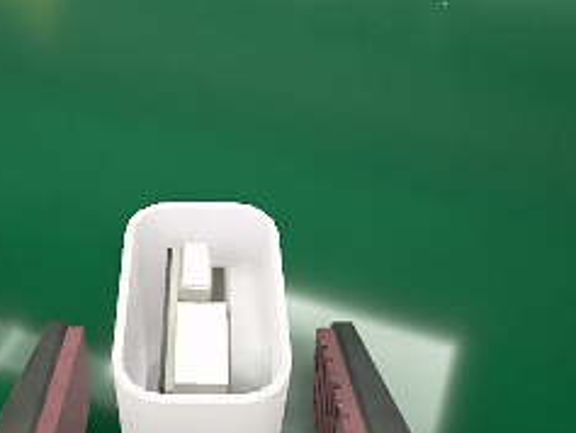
> Does point column 460, row 171 or point column 44, row 45 sit farther from the camera? Tell me briefly.
I think point column 44, row 45.
> Not the pixel distance, the real one: how far is point column 460, row 178 from point column 44, row 45, in meters? Tell me briefly.
Somewhere around 0.150 m.
> Taking depth into account, what's the distance between point column 421, row 154 and point column 455, row 86, in meters? Tell me briefly.
Somewhere around 0.042 m.
> Find out if point column 460, row 178 is farther than 0.3 m from the camera
No.
> I need the actual distance from point column 460, row 171 to point column 521, row 149, not the on-screen one. (Unit: meters) Tell me briefly.
Estimated: 0.024 m.
> What's the depth to point column 421, row 154, in meters? Tell me briefly.
Maybe 0.236 m.
> Tell me which of point column 521, row 149 and point column 74, row 203 sits nearer to the lens. Tell me briefly.
Looks like point column 74, row 203.
> Need depth of point column 455, row 86 from the camera. (Unit: meters) Tell me briefly.
About 0.266 m.
